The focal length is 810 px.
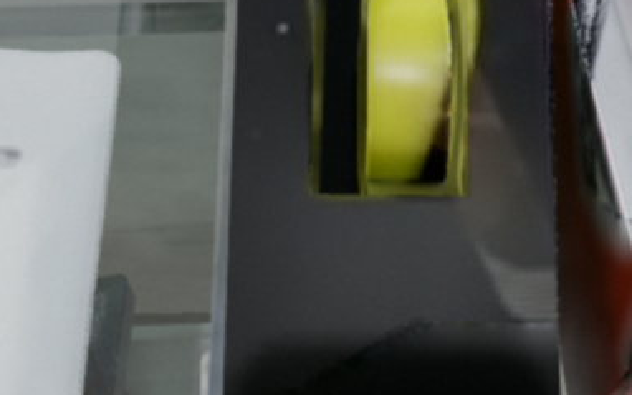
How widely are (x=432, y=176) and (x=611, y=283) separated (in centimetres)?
3.3

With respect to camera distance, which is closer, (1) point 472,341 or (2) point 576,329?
(1) point 472,341

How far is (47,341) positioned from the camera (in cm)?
16.9

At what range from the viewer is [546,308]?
11.4cm

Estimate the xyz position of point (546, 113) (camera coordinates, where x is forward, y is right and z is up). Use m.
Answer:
(0.119, 0.034, 0.013)

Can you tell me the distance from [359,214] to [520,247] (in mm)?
24

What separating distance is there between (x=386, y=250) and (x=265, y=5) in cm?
4.2

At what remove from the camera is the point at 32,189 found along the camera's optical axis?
190 millimetres

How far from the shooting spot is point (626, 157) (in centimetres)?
12.4

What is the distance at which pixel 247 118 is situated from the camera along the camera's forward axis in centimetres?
12.2

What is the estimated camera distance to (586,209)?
0.448ft

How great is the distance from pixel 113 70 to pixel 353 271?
0.382 ft

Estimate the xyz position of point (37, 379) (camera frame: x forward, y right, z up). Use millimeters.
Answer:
(165, -56, -37)

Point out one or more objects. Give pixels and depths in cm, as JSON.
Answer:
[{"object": "yellow tape roll", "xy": [401, 71], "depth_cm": 11.9}]

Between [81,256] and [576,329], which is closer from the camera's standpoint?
[576,329]

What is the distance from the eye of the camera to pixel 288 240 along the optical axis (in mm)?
118

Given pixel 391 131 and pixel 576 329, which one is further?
pixel 576 329

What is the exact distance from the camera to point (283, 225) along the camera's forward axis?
11.9 cm
